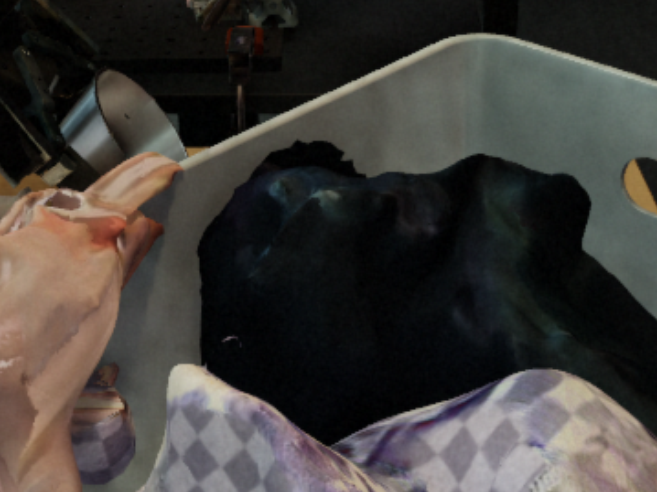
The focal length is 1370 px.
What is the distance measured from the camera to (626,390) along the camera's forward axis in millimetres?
539

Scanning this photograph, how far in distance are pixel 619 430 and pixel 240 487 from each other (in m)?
0.13

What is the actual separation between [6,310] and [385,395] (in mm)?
161

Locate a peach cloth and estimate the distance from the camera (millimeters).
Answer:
(61,264), 504 millimeters

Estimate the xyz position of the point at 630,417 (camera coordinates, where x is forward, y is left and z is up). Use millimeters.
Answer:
(510, -105, -60)

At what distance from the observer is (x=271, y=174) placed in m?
0.56

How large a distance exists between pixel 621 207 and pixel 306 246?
0.705 ft

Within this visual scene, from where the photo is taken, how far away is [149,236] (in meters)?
0.56

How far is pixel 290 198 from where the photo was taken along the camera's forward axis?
1.797 ft

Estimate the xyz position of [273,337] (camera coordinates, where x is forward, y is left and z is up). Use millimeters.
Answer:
(531, 21, -35)

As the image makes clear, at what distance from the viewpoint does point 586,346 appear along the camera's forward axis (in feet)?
1.79

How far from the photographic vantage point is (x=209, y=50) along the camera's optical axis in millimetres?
1064

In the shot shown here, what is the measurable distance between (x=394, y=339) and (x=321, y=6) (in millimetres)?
665

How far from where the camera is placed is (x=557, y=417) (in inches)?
19.17

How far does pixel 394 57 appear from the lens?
1.08 meters
